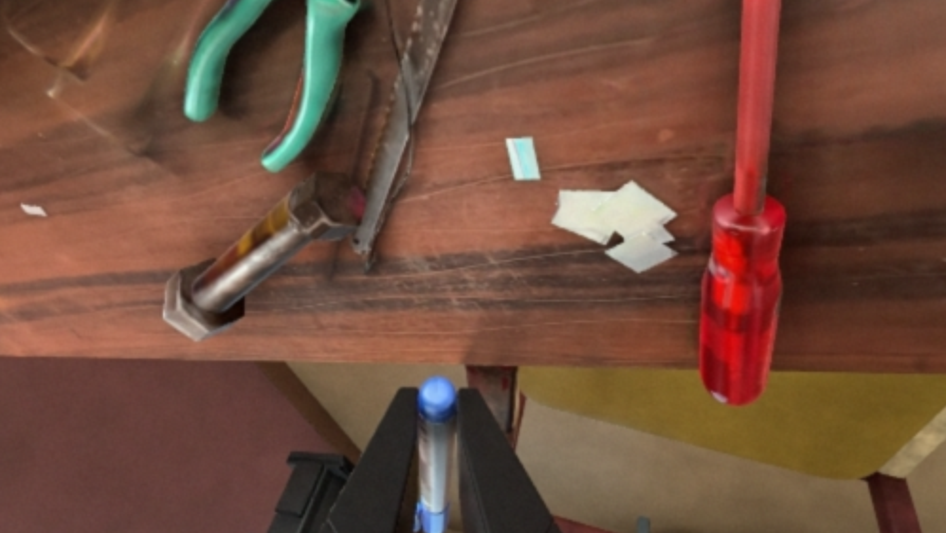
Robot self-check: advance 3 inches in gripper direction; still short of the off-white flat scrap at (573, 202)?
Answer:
Yes.
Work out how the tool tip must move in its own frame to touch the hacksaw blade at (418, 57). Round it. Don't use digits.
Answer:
Zero inches left, then two inches up, then five inches forward.
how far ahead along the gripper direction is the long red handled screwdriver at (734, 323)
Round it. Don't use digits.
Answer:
Three inches.
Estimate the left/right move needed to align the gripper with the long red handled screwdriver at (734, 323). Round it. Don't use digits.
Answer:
Four inches right.
